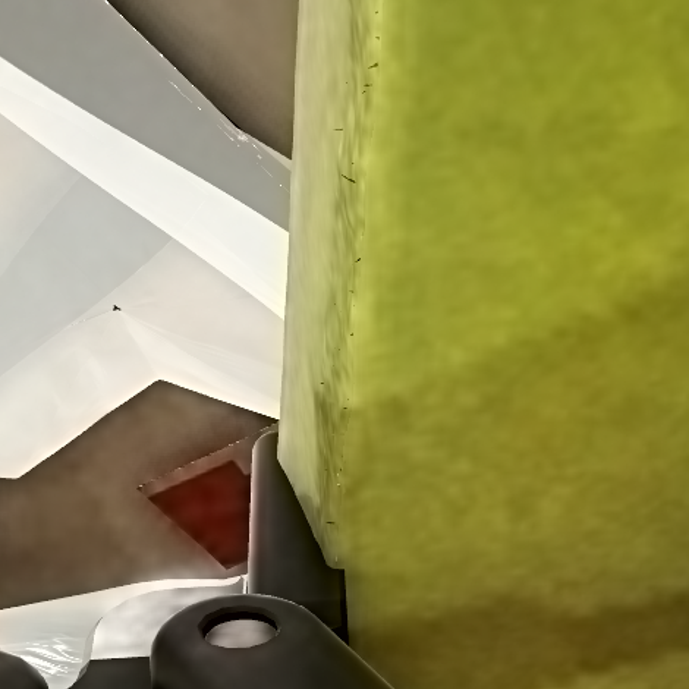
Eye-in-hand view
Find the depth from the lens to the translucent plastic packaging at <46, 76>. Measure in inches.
9.8 inches

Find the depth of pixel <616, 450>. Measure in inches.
5.0 inches

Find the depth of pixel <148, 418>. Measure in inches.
12.2 inches

